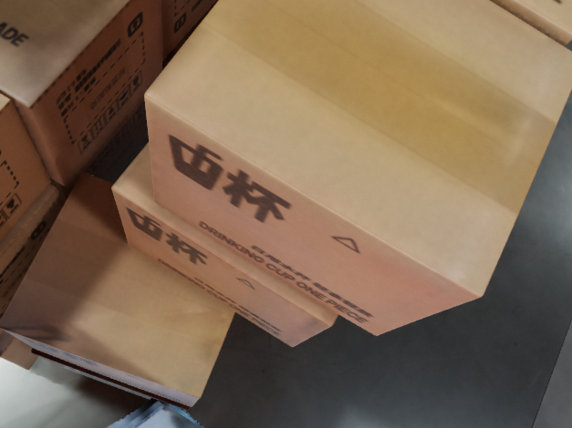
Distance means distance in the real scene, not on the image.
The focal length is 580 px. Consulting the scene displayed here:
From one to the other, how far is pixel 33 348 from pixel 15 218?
0.150 meters

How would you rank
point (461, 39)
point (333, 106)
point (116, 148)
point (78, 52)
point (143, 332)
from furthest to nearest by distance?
1. point (116, 148)
2. point (143, 332)
3. point (78, 52)
4. point (461, 39)
5. point (333, 106)

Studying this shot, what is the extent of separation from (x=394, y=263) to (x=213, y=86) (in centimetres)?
9.8

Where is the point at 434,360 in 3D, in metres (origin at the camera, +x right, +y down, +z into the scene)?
(0.186, 0.183, 0.707)

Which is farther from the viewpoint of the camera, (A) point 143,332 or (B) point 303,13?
(A) point 143,332

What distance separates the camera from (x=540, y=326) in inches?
29.53

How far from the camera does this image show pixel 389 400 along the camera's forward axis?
68.0cm

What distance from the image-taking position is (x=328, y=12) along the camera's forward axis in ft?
0.801

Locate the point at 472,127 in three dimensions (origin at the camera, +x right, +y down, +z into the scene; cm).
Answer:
(7.7, -3.6, 23.9)

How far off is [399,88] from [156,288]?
26.4 cm

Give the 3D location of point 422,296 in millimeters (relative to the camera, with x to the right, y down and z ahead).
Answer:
(58, 35, 243)

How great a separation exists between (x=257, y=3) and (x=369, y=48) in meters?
0.049

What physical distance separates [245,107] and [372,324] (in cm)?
14.8

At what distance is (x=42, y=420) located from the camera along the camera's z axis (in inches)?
23.91

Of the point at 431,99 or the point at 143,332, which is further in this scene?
the point at 143,332

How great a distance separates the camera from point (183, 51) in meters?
0.226

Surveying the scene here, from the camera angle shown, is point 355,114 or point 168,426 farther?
point 168,426

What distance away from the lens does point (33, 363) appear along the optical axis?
0.621m

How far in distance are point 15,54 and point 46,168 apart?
0.106 metres

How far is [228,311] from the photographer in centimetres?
43.7

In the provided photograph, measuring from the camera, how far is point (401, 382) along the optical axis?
2.264 ft

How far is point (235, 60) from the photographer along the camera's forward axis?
229mm

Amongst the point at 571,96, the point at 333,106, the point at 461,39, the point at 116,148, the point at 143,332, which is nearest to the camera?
the point at 333,106
